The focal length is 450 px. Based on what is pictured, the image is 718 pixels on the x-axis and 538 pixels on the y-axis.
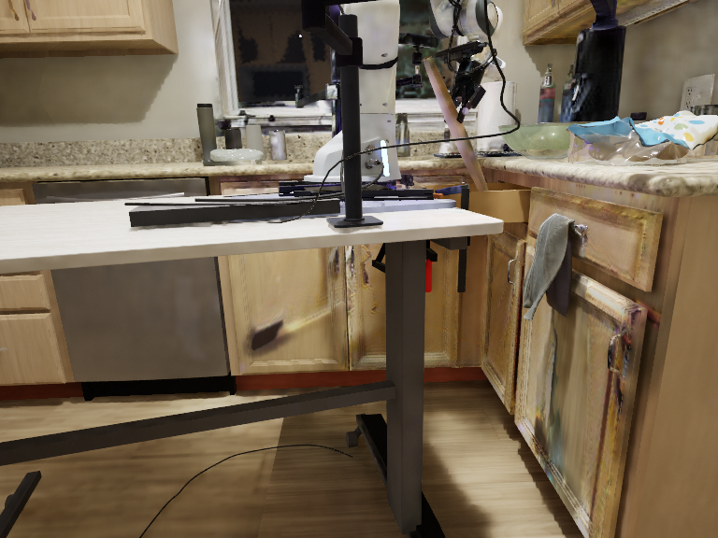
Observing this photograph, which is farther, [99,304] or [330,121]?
[330,121]

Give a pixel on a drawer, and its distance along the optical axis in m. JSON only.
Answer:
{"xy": [631, 261], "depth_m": 0.798}

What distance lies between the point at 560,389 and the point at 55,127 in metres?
2.321

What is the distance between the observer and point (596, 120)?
1616 mm

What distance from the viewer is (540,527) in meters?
1.173

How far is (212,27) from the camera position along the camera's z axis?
1.990 meters

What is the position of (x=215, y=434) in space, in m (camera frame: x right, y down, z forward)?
(-0.505, 0.584, 1.590)

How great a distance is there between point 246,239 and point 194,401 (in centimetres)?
136.9

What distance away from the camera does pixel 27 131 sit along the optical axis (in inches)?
81.63

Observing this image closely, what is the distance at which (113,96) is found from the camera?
6.715 ft

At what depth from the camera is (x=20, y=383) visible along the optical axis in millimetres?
1733

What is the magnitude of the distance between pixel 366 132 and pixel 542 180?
1.750 feet

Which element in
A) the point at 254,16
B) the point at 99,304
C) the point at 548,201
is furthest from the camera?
the point at 254,16

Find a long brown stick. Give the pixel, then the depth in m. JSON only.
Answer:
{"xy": [439, 83], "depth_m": 1.214}

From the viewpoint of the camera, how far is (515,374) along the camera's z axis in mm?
1425

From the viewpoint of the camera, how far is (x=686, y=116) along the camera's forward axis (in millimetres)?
1071

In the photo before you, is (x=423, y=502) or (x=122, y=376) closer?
(x=423, y=502)

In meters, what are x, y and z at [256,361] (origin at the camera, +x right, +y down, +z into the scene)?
(-0.397, 0.357, 1.753)

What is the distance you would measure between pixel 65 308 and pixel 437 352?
55.20 inches
